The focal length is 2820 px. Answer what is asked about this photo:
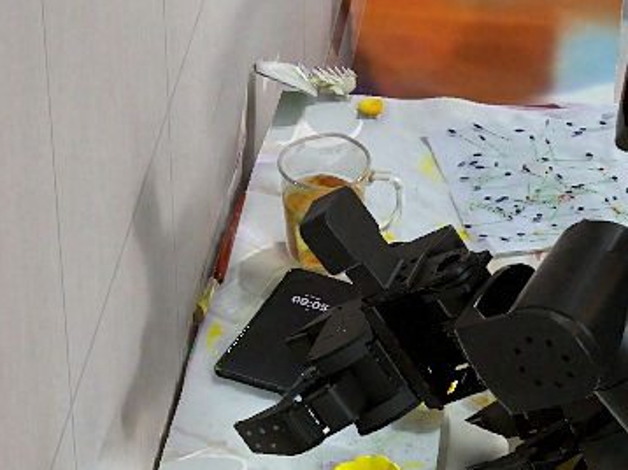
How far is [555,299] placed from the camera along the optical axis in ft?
6.194

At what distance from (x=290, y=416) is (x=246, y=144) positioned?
0.828 meters

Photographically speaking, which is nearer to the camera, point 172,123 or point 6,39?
point 6,39

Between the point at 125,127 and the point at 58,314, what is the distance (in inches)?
9.70

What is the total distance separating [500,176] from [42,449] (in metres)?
0.896

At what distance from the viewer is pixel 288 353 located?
249.6 cm

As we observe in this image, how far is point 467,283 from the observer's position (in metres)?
1.964

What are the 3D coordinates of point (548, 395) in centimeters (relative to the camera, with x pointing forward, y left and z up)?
(191.6, -15.9, -10.9)

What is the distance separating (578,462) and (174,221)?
40.4 cm

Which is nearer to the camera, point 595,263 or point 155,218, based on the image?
point 595,263

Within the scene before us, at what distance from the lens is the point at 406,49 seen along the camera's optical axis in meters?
3.618

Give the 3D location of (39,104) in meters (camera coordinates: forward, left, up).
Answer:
(1.845, 0.180, 0.086)

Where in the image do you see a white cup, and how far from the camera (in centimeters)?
[476,449], 231.7 centimeters

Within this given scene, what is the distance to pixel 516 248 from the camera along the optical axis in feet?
8.646

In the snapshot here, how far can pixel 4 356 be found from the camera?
5.887 feet

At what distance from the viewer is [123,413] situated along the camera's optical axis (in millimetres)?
2241

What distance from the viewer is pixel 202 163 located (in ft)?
8.374

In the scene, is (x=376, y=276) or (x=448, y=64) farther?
(x=448, y=64)
